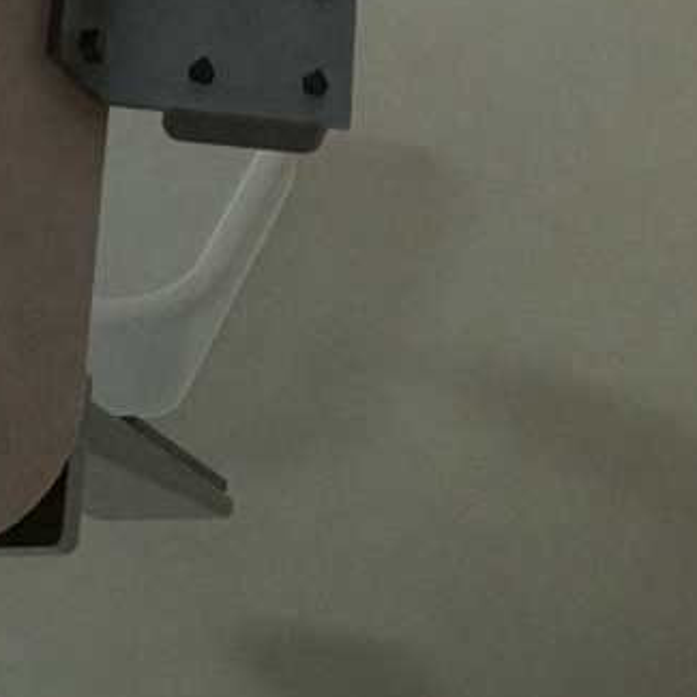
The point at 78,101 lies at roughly 33cm from the camera.
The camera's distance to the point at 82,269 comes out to 33cm.
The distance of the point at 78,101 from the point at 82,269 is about 2cm.
